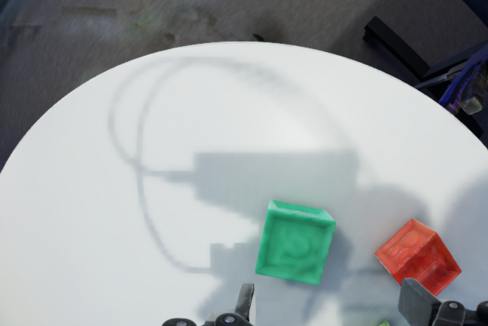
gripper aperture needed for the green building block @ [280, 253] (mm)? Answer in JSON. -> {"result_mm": 53}
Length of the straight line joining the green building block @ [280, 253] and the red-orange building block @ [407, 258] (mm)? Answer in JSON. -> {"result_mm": 107}
